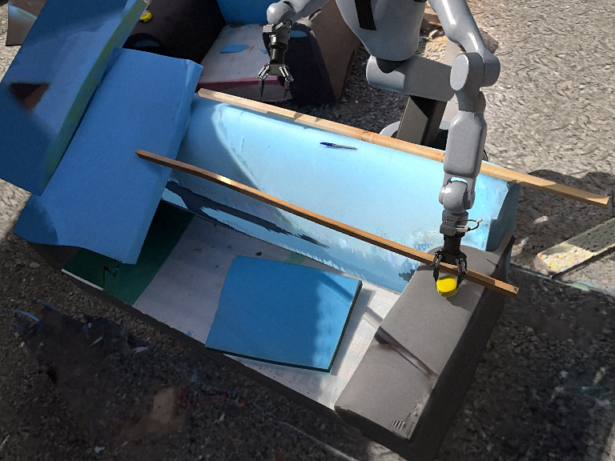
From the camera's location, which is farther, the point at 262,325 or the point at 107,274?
the point at 107,274

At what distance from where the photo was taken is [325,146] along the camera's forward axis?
7.346ft

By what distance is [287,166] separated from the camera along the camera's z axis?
7.641 ft

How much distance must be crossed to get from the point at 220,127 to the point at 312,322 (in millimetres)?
854

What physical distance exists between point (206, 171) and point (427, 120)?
909mm

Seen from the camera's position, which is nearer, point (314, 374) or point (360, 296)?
point (314, 374)

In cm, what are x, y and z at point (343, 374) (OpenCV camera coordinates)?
(13.0, 52.9, 228.0)

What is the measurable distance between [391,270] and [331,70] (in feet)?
4.542

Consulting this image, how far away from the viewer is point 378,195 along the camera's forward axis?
2.138 metres

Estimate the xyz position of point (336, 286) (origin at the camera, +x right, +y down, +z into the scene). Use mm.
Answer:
(115, 222, 2449)

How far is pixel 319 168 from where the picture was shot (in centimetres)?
224.4

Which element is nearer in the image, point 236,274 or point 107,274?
point 236,274

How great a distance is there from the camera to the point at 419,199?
2.052 metres

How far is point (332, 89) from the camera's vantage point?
3.345 metres

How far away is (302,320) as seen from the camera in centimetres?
240.1

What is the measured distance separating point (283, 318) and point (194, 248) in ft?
2.258

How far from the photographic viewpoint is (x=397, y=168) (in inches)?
82.43
